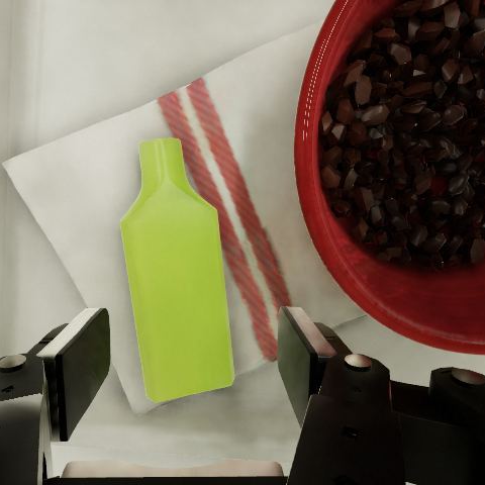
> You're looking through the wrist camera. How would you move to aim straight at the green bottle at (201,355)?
0 in right, then 1 in down
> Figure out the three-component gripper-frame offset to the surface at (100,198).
2 in left, then 2 in up, then 2 in forward
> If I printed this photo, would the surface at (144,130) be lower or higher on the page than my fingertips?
higher
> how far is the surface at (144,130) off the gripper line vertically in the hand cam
3 in up
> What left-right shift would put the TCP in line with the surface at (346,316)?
3 in right
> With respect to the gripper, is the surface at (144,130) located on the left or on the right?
left
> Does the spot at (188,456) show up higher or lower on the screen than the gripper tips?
lower
